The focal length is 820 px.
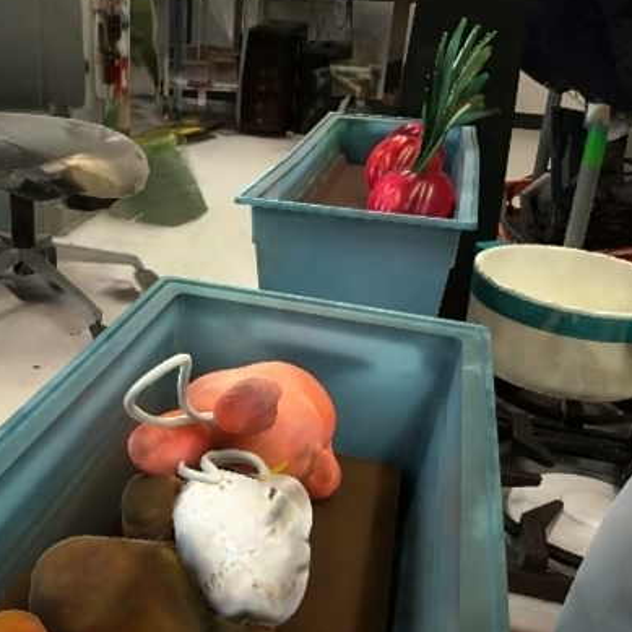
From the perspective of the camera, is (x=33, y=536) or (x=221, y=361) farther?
(x=221, y=361)

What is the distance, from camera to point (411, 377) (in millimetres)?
244

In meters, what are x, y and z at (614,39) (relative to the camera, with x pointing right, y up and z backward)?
(0.387, 0.359, -1.102)

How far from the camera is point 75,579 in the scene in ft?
0.447

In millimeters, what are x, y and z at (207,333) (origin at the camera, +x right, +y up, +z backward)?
(-34, -6, -252)

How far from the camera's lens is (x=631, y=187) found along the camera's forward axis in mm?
1463

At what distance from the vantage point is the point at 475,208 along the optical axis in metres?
0.363

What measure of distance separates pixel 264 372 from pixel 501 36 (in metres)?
0.440

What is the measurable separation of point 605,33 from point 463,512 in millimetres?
1084

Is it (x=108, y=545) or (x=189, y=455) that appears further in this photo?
(x=189, y=455)

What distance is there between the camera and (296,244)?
0.366m

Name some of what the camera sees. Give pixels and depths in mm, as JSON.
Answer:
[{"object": "red vegetable", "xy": [423, 186], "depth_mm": 392}, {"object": "pink orange plush toy", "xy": [229, 408], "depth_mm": 161}]

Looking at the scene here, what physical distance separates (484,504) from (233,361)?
11.0 centimetres

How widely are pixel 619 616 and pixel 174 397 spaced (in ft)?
0.523

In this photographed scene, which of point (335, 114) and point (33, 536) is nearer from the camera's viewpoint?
point (33, 536)

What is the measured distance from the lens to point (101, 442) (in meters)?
0.199

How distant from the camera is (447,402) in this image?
0.241 m

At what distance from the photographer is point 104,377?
19.7cm
